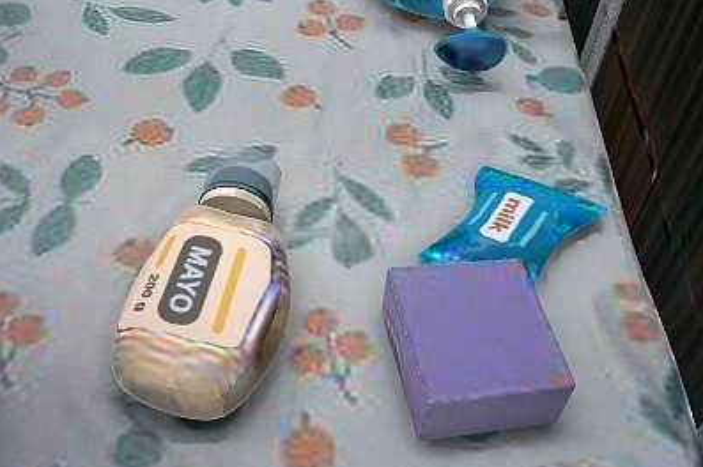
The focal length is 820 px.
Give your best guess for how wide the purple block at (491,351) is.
3.3 in

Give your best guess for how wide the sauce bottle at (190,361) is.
3.1 in

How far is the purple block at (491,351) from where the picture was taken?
15.7 in

